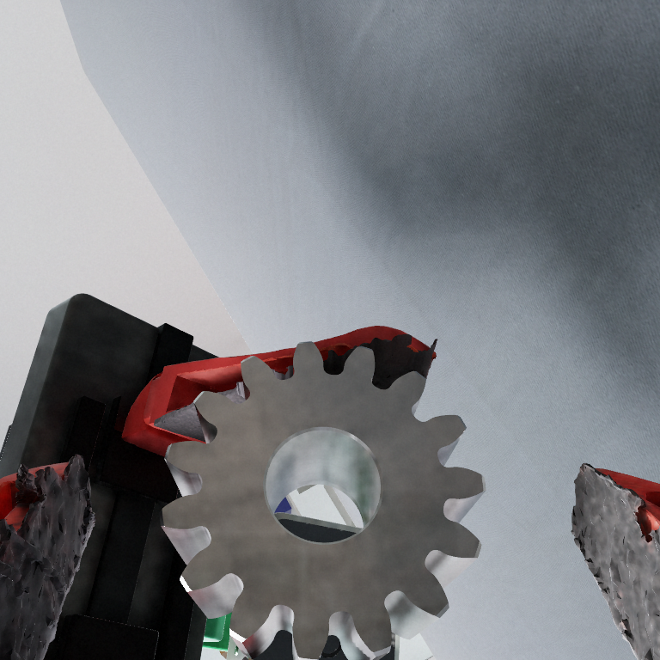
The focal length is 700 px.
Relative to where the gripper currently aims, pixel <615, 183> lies 83 millimeters to the right and 40 millimeters up.
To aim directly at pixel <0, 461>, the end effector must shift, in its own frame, down.
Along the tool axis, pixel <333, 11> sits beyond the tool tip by 242 millimeters.
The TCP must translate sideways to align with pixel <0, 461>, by 70 millimeters to the left.
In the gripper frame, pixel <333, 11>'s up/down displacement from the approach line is 109 millimeters up.
